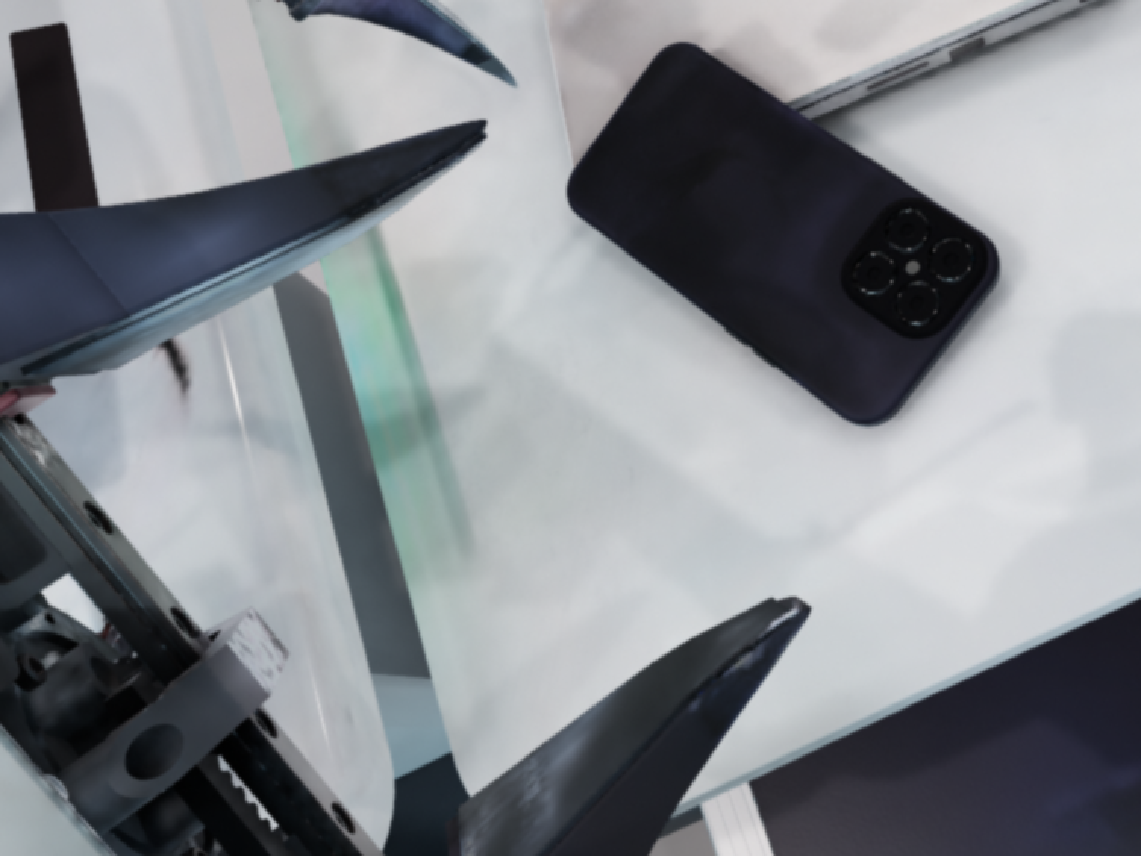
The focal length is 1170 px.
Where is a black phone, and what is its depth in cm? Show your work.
Location: (687, 212)
Endpoints: (716, 322), (845, 143)
Apparent span = sqrt((845 - 716)^2 + (322 - 143)^2) = 221 px
Actual span ≈ 8.0 cm
Distance from the camera = focal length * actual span / apparent span = 1170 * 8.0 / 221 = 42.4 cm
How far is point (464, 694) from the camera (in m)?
0.453
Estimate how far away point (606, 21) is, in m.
0.494
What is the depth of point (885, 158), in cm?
44.9
